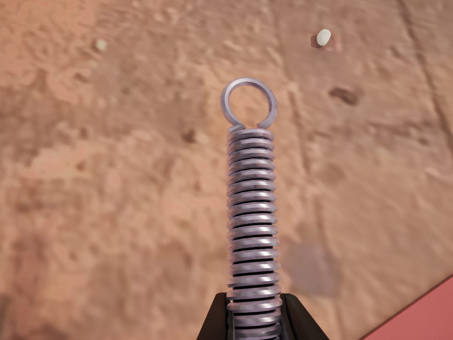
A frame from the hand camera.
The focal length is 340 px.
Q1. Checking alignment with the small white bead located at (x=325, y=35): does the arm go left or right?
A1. Right.

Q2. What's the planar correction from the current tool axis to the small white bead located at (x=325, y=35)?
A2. Right by 6.1 cm; up by 5.5 cm.

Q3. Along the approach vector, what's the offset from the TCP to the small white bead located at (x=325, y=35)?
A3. 18.4 cm.

